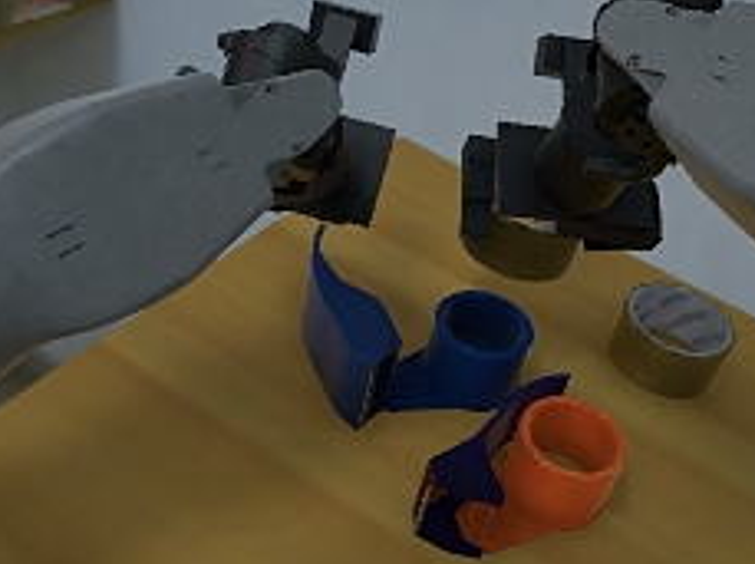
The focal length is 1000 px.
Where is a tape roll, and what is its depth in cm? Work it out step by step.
Position in the image: (677, 308)
Edge pixels: (617, 313), (721, 365)
Size in the image = sqrt((721 - 617)^2 + (365 - 313)^2) = 116 px
True size ≈ 8.8 cm
Depth = focal length * true size / size in the image = 1000 * 8.8 / 116 = 75.9 cm
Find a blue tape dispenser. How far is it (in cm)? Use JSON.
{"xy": [361, 344], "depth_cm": 66.2}
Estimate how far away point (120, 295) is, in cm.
43.5
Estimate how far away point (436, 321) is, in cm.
71.2
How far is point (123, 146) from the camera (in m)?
0.427
